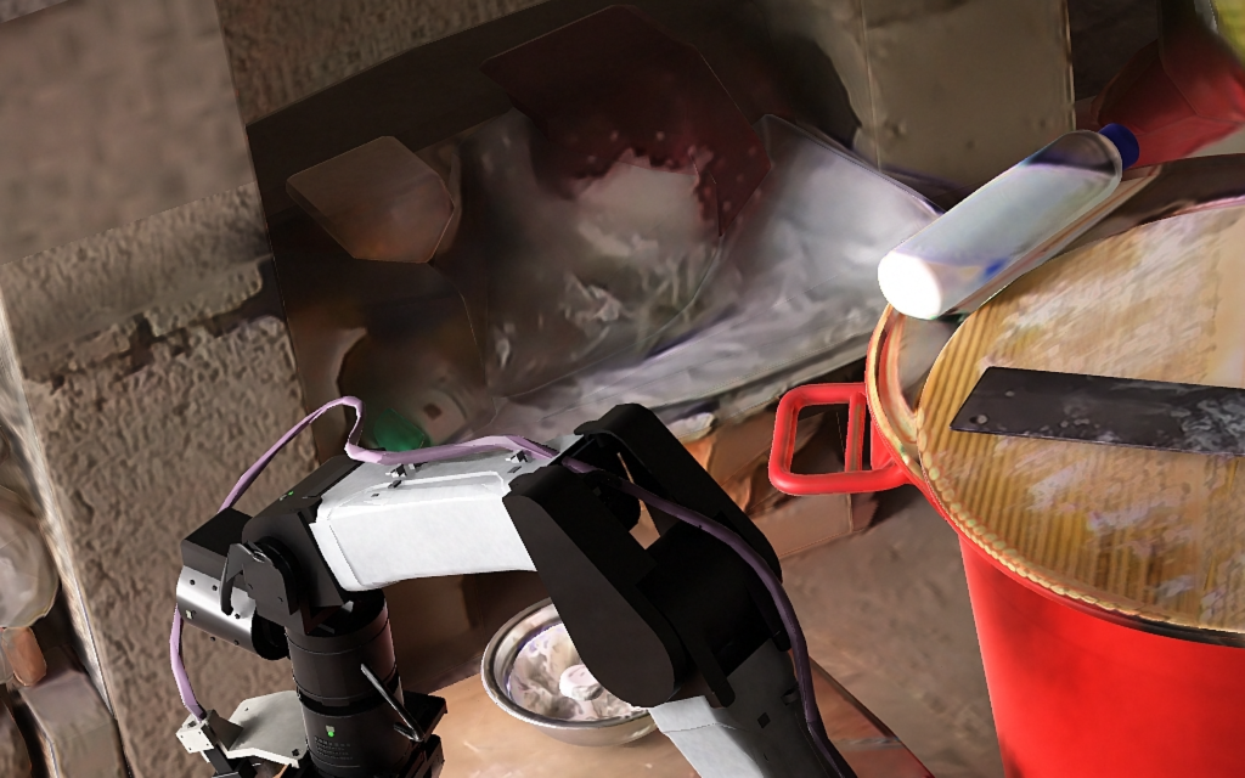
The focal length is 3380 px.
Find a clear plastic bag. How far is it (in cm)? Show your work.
Location: (585, 241)
Edges: (527, 116), (626, 346)
Apparent span = √((626 − 527)² + (346 − 116)²) = 250 px
Physical span ≈ 19.8 cm
Depth = focal length × physical span ÷ apparent span = 3380 × 19.8 ÷ 250 = 267.7 cm
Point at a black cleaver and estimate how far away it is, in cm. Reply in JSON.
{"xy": [1009, 396], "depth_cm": 197.0}
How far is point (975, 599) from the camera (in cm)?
206.6
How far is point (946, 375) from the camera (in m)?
2.01
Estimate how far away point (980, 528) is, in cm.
186.9
